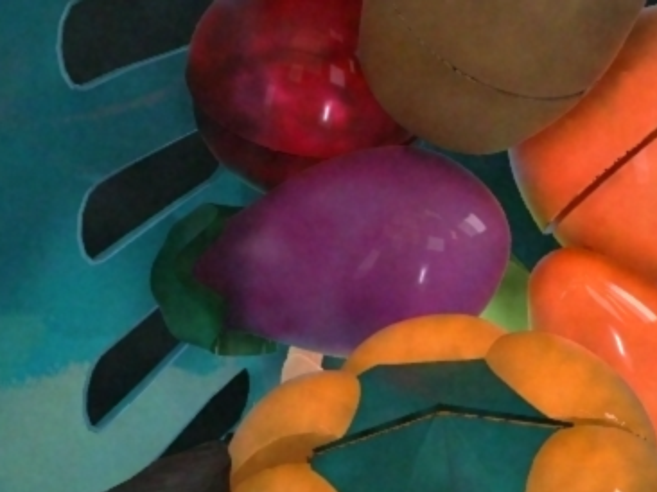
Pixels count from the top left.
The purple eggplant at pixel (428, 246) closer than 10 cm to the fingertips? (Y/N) Y
